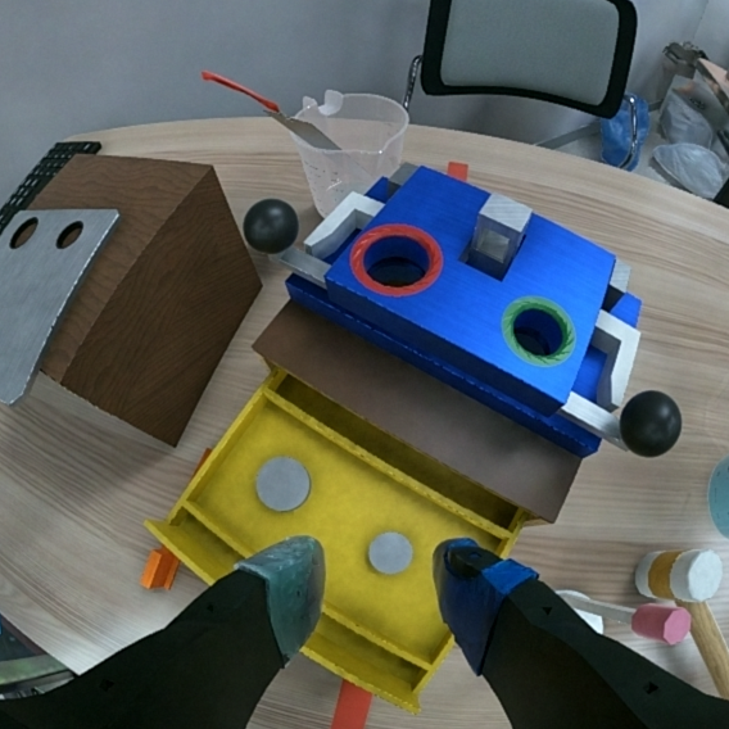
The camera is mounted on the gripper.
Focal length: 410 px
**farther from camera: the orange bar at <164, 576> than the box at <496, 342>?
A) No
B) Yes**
B

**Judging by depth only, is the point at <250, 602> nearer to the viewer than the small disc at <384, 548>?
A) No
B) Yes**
B

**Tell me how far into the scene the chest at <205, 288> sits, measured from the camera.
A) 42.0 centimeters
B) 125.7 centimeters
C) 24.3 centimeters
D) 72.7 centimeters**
C

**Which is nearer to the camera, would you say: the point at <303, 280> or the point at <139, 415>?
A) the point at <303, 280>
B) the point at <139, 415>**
A

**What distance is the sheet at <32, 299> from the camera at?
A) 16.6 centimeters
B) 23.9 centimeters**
A

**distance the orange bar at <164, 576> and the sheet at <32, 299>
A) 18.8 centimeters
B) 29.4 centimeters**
A

